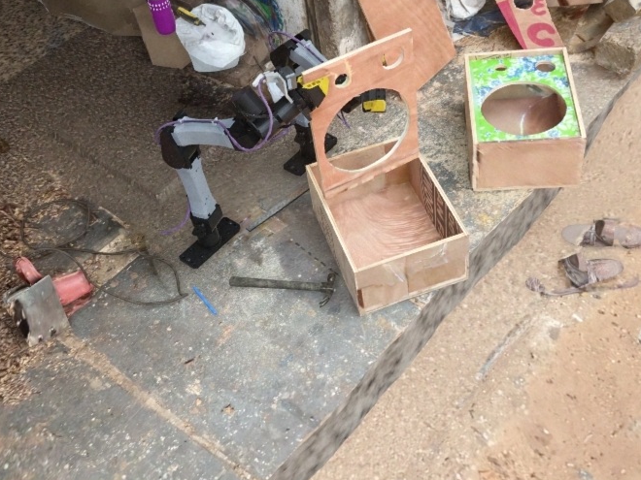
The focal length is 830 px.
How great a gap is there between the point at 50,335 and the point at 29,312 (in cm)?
8.9

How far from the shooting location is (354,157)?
2419 mm

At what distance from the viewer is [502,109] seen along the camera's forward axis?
107.52 inches

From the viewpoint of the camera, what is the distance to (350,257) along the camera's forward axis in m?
2.149

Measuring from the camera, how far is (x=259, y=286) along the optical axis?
7.700 feet

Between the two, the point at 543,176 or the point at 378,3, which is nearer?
the point at 543,176

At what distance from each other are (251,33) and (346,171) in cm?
97.1

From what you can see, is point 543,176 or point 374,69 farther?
point 543,176

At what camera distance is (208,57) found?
9.592ft

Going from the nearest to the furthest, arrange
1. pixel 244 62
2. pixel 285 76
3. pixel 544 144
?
pixel 285 76, pixel 544 144, pixel 244 62

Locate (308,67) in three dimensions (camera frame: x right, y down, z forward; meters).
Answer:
(-0.033, -0.480, 2.346)

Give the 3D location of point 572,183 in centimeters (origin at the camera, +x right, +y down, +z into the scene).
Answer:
(75.1, -16.8, 246.5)

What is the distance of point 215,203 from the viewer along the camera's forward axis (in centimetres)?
236.3

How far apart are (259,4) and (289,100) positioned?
104.3 centimetres

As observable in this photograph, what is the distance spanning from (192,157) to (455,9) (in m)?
1.270

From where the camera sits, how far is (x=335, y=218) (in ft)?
8.184

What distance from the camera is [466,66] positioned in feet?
8.571

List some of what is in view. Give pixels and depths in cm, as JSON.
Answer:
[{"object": "white crumpled bag", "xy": [225, 34], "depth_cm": 294.9}, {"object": "plywood panel", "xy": [360, 79], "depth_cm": 202.5}, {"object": "red power saw", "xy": [48, 315], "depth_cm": 231.3}, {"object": "floral speaker box", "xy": [522, 150], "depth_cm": 237.8}]
